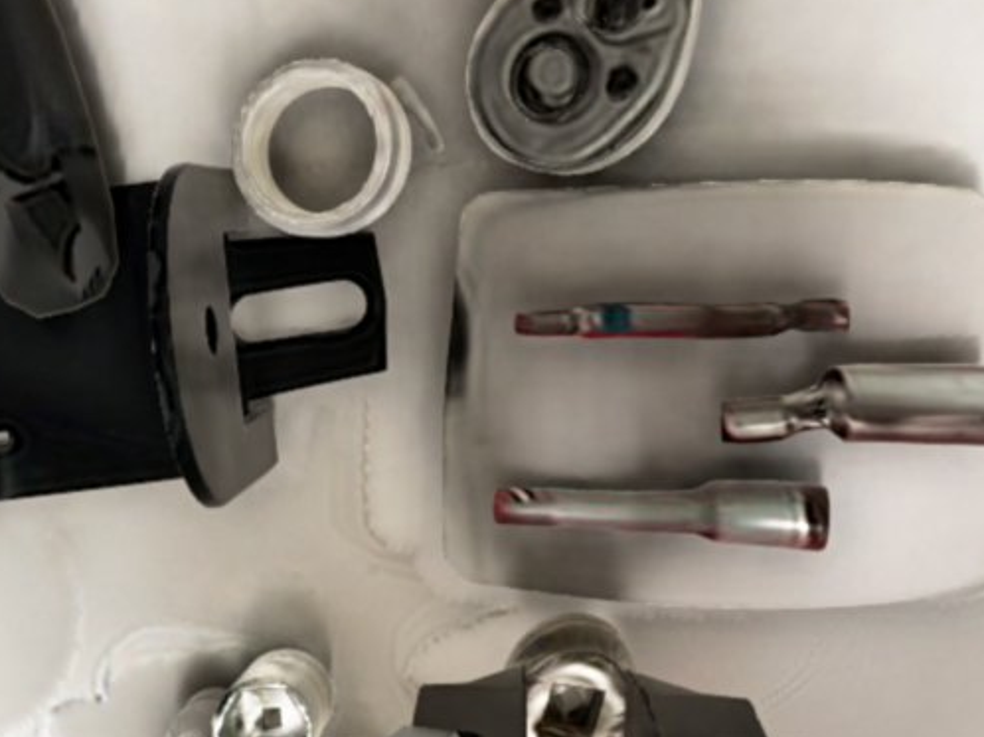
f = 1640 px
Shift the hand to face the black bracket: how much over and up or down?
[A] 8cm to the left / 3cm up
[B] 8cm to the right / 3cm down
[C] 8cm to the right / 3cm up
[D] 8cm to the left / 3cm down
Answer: [A] 8cm to the left / 3cm up
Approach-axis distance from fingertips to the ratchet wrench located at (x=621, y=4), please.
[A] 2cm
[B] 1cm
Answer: [A] 2cm
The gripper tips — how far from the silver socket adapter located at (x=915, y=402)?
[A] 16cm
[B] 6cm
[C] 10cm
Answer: [B] 6cm
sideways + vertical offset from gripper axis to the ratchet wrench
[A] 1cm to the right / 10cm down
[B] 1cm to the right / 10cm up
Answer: [B] 1cm to the right / 10cm up
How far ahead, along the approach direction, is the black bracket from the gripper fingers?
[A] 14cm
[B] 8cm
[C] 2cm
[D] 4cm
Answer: [D] 4cm
